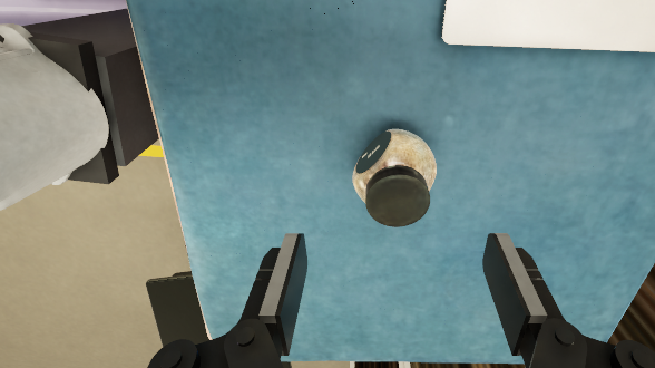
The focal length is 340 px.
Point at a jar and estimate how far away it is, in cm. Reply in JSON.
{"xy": [369, 164], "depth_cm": 36.5}
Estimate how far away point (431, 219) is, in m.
0.473
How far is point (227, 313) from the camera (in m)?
0.550
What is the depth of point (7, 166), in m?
0.289
